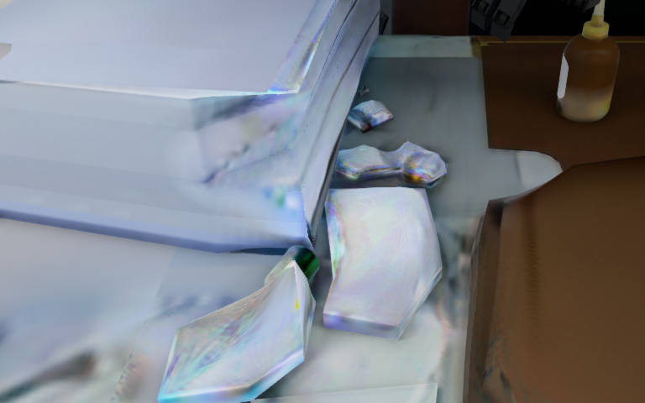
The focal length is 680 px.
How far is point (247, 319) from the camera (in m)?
0.617
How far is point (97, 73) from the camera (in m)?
0.677
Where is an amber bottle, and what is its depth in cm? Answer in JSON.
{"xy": [579, 96], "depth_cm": 88.5}
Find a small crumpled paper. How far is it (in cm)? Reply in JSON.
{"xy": [368, 112], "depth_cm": 93.4}
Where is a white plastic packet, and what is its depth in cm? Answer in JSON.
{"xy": [261, 323], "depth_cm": 61.0}
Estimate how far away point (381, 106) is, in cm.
94.5
